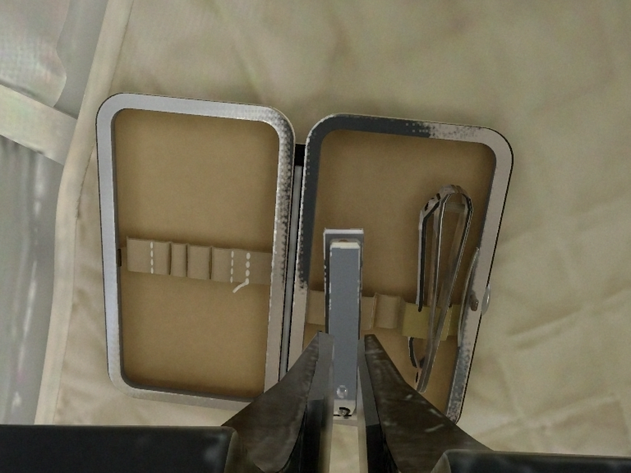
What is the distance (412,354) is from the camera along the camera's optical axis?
180 mm

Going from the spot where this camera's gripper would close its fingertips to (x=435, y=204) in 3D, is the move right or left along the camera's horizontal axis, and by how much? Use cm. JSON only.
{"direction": "right", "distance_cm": 2.8}

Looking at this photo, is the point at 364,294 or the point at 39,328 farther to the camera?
the point at 39,328

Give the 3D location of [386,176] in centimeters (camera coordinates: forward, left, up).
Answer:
(16.8, -2.2, 1.8)

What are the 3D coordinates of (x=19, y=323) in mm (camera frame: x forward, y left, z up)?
(216, 116, -34)

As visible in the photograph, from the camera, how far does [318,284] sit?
0.182 metres

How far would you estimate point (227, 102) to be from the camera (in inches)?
6.30

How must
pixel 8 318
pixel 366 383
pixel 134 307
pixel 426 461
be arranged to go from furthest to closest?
pixel 8 318 > pixel 134 307 > pixel 366 383 > pixel 426 461

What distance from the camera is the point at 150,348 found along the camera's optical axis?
19.6cm

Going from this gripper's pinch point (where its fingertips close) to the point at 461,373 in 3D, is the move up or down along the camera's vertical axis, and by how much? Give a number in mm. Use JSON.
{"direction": "down", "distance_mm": 21}

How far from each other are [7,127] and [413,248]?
5.61 inches

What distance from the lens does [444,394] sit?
191mm

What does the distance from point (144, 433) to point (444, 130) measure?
13.7cm

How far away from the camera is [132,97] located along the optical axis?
0.529 feet

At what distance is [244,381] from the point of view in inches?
7.75

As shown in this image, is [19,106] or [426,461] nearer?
[426,461]

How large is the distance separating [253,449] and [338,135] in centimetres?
10.9

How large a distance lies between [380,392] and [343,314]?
0.159 ft

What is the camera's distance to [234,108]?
16.0cm

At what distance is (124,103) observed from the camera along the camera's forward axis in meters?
0.162

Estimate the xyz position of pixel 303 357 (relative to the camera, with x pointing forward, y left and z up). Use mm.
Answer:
(123, 3, -27)

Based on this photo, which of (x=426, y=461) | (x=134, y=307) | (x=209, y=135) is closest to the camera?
(x=426, y=461)

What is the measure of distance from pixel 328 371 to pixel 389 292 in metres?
0.075

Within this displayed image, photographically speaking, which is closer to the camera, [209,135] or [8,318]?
[209,135]

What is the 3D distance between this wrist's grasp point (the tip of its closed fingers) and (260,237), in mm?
49

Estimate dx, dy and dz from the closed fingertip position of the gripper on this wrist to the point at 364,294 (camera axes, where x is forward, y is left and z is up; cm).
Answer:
(3.8, -0.9, 0.5)

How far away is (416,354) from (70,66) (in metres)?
0.150
